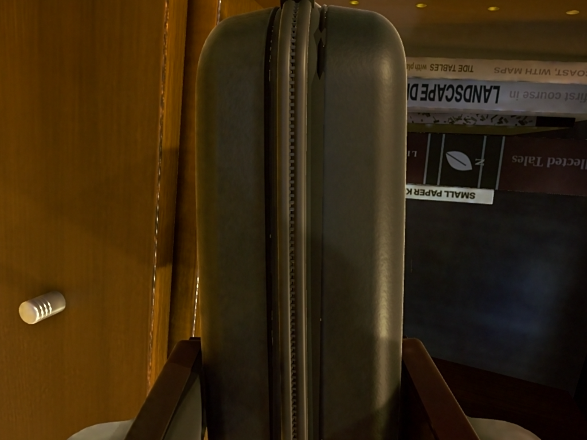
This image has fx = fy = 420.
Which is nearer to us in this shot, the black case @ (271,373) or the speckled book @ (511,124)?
The black case
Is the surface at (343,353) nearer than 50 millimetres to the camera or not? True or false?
False
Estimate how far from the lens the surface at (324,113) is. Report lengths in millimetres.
Roughly 71 millimetres
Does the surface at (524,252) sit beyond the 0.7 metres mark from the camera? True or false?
False
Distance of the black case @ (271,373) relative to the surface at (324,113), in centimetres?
Roughly 4.9 centimetres
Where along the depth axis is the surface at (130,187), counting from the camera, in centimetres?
Roughly 19.5 centimetres
